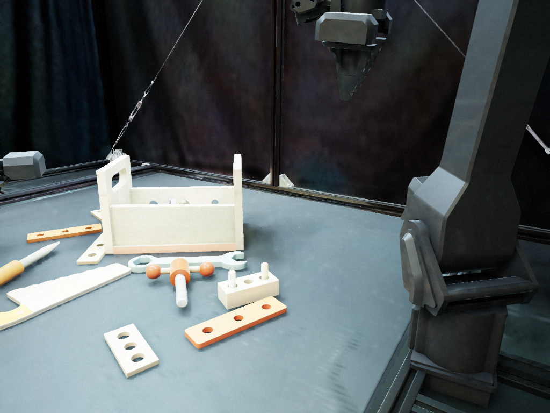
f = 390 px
closer one? point (191, 179) / the saw seen at (74, 287)
The saw seen at (74, 287).
Camera distance of the wooden block seen at (255, 288)? Report lengths in mm. Write numbers in words.
Four hundred forty-eight millimetres.
Between the toy vise screw seen at (180, 282) and the wooden toolbox seen at (166, 234), what's closest to the camera?
The toy vise screw.
Which is closest to the camera between point (434, 409) and the long wooden strip seen at (91, 251)?
Point (434, 409).
am i right that point (82, 15) is further from camera than point (29, 369)
Reply YES or NO.
YES.
